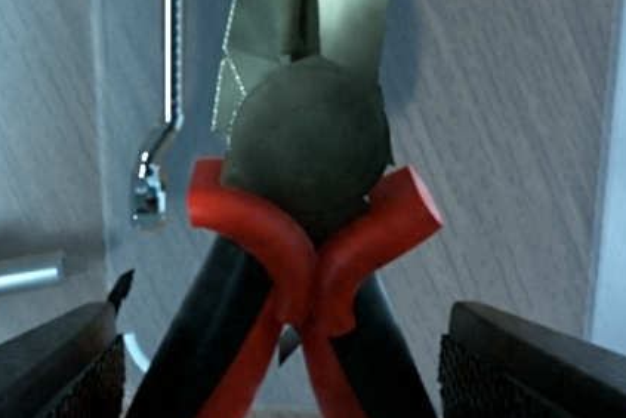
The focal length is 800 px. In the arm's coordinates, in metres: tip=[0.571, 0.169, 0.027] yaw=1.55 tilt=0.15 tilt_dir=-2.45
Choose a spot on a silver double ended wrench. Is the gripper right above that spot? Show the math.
Silver double ended wrench: pixel (144, 211)
Going straight down, the gripper lands at: (306, 124)
Offset right in the image ≈ -0.043 m
Offset up in the image ≈ -0.026 m
Image right, in the arm's axes = (cos(yaw), sin(yaw)) = (cos(1.55), sin(1.55)) = (0.021, 1.000)
Image up, in the arm's axes = (-sin(yaw), cos(yaw)) = (-1.000, 0.021)
Move = offset right * image right + offset up * image up = -0.043 * (0.021, 1.000) + (-0.026) * (-1.000, 0.021) = (0.025, -0.044) m
New position = tip + move = (0.571, 0.169) + (0.025, -0.044) = (0.596, 0.125) m
Distance to move = sqrt(0.025^2 + (-0.044)^2) = 0.051 m
Lined up (within 0.02 m)? 0.051 >= 0.02, so no
